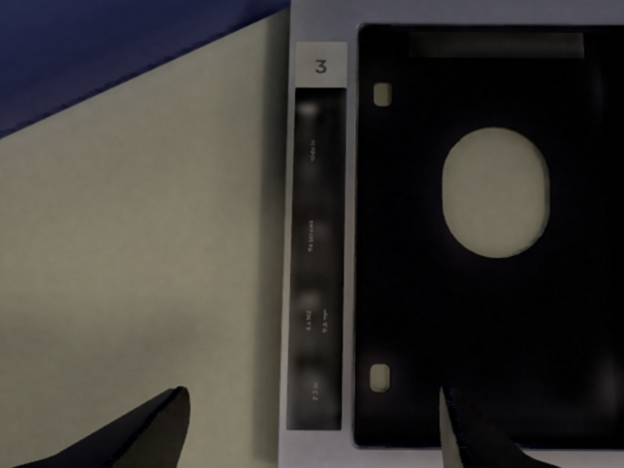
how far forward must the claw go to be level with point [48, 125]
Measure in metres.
~0.099 metres
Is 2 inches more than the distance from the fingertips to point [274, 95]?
no
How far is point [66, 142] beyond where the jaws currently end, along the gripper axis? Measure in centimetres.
~9.7 centimetres
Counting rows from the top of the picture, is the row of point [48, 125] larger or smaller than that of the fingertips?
smaller
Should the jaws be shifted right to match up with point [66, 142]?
no
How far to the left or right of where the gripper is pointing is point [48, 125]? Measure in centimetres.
left 8.1 centimetres
